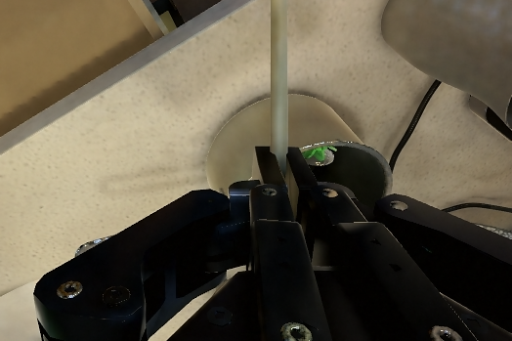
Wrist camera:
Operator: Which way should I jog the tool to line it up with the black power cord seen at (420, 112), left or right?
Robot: right
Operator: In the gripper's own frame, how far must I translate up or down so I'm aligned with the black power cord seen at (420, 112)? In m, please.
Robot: down by 0.068
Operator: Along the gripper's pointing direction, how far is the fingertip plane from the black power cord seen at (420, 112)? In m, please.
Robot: 0.293
